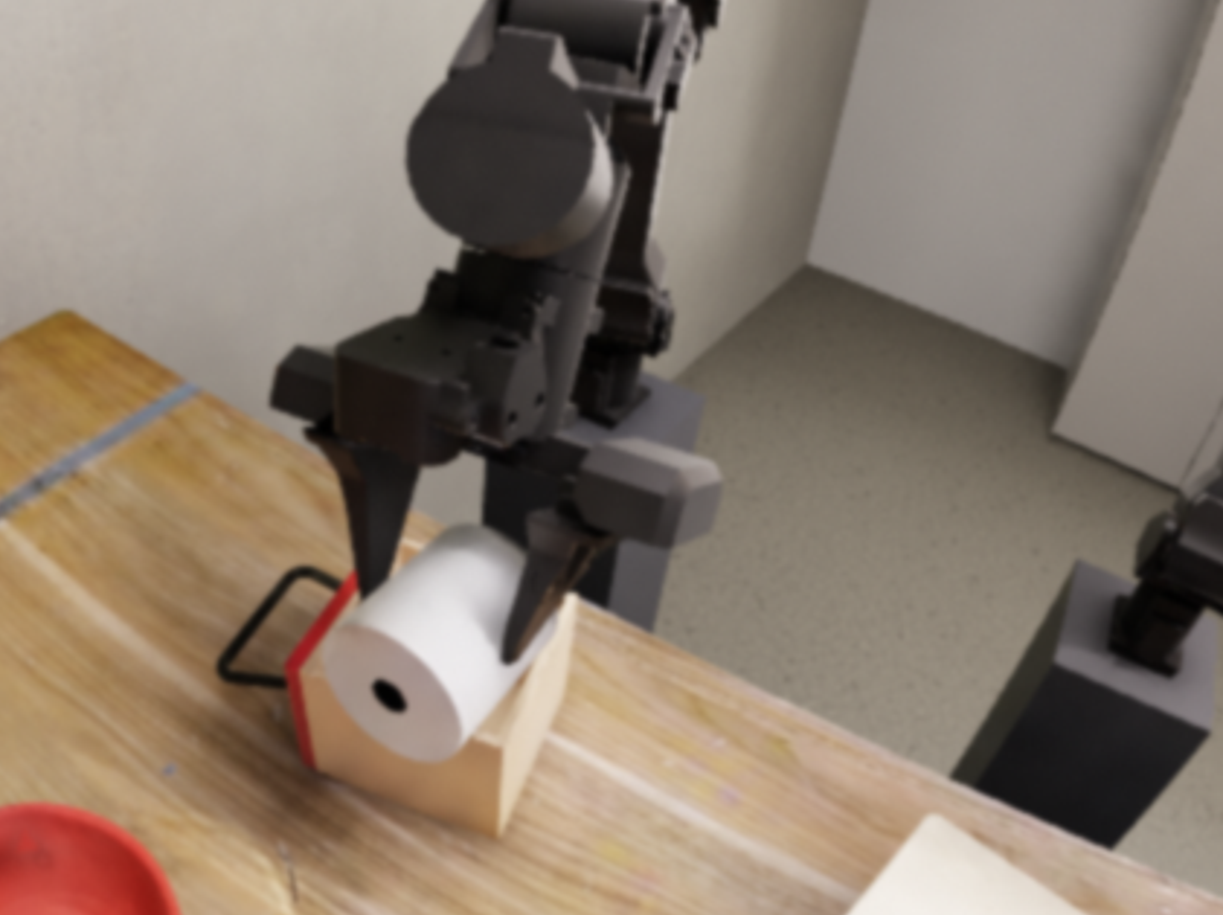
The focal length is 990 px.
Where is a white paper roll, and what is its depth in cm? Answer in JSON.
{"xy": [411, 657], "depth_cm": 35.9}
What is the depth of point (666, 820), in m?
0.534
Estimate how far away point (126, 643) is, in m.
0.553
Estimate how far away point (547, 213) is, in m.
0.278
